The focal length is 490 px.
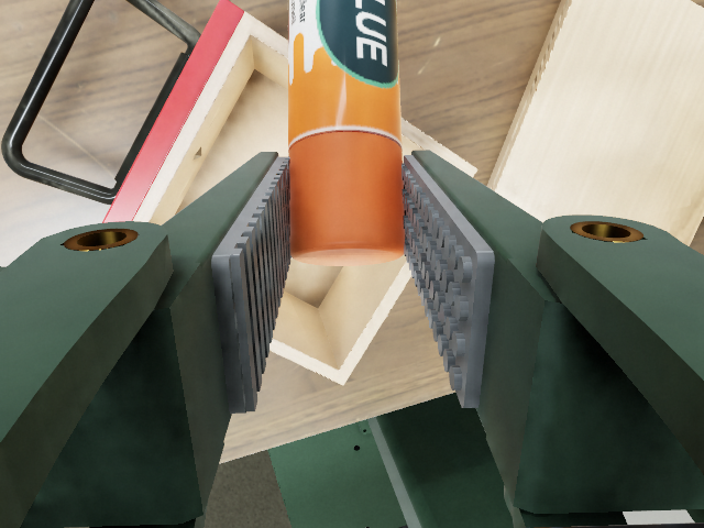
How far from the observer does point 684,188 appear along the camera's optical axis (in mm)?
318

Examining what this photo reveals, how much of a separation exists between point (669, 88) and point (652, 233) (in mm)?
323

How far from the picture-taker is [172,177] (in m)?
0.190

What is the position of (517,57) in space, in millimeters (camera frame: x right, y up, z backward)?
(99, 123, -293)

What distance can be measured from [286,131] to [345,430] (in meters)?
0.785

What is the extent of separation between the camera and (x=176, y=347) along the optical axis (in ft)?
0.140

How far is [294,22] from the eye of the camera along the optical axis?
0.116 meters

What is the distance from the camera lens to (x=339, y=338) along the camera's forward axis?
0.243 metres

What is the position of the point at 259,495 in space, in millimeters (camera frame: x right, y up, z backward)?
(-251, -625, -1321)

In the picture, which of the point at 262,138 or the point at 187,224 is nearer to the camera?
the point at 187,224

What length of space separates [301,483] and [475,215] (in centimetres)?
100.5

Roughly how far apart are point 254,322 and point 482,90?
0.272 m

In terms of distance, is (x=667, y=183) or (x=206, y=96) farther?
(x=667, y=183)

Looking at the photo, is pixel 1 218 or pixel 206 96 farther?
pixel 1 218

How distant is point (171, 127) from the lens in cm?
18.6

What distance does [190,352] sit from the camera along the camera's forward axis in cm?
4.7

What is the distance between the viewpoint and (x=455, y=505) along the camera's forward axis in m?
0.524
